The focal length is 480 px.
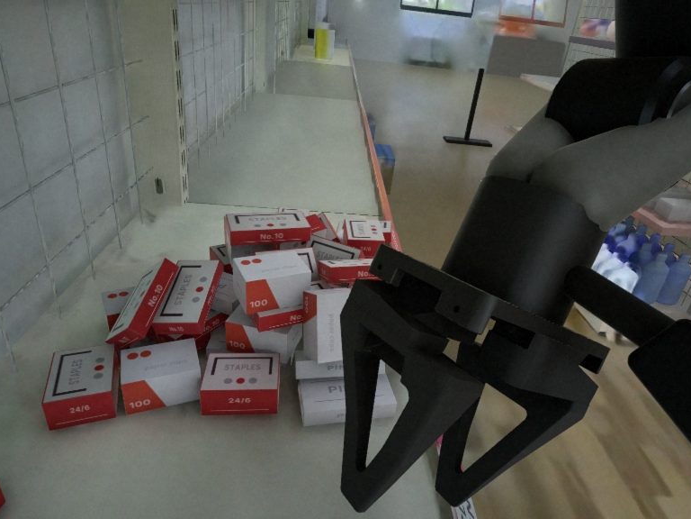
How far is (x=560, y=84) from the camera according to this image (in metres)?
0.215

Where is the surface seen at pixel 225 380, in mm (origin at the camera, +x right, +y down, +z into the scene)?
(-84, 85, 340)

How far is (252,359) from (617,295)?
265 mm

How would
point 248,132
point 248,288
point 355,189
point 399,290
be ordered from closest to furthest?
point 399,290 < point 248,288 < point 355,189 < point 248,132

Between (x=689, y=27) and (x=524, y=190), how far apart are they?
4.26 inches

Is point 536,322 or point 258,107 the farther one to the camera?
point 258,107

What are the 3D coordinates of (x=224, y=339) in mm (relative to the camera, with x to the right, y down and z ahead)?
(-99, 65, 397)

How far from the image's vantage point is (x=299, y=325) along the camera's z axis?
391mm

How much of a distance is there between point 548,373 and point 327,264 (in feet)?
0.791

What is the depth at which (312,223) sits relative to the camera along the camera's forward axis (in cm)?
47.5

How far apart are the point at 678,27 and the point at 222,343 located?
353mm

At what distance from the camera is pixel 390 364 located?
18.5 centimetres

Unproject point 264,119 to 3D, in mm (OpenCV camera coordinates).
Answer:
(-193, -337, 1158)

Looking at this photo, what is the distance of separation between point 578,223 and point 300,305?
0.238m

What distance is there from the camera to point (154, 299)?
372 millimetres

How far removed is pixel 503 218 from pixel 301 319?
222 millimetres

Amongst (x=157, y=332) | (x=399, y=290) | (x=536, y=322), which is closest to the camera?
(x=536, y=322)

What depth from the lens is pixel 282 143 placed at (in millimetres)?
982

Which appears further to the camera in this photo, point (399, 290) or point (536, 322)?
point (399, 290)

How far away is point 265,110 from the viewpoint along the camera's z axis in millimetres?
1247

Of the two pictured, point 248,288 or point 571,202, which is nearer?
point 571,202

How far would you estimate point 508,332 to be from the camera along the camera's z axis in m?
0.182

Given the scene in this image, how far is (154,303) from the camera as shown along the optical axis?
1.218ft
